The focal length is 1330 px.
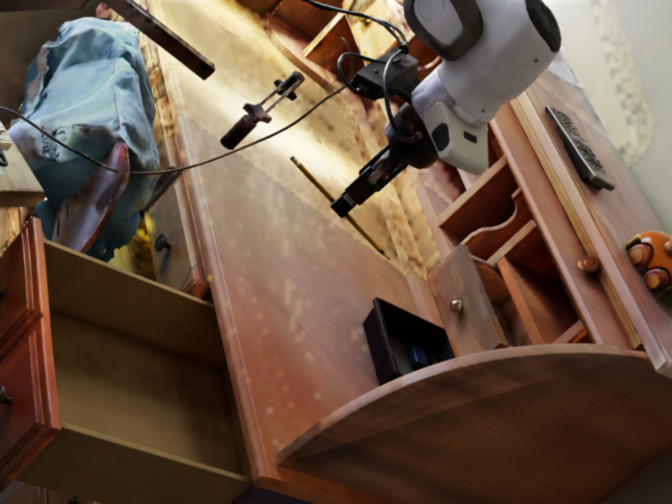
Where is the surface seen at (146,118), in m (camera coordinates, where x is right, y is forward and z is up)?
(-0.297, 2.083, 0.210)

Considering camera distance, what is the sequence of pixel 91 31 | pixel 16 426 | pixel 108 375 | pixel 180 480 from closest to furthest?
pixel 16 426 < pixel 180 480 < pixel 108 375 < pixel 91 31

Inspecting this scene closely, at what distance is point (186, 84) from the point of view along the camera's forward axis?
2287 millimetres

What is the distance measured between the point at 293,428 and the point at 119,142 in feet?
1.624

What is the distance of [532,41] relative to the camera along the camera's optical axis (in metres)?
1.445

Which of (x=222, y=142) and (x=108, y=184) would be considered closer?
(x=222, y=142)

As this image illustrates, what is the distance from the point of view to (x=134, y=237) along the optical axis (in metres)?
2.347

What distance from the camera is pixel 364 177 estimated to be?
1.550 meters

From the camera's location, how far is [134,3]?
1752mm

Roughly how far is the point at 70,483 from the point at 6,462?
0.098 metres

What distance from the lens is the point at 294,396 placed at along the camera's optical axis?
6.128 ft

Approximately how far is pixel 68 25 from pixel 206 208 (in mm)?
374

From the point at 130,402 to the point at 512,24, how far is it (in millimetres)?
800

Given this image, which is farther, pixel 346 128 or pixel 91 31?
pixel 346 128

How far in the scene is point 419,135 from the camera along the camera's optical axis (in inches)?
59.79

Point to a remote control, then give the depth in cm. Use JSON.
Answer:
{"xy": [573, 147], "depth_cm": 198.2}

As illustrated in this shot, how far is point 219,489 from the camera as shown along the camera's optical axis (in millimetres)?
1757

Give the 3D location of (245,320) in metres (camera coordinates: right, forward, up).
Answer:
(-0.131, 1.914, -0.099)
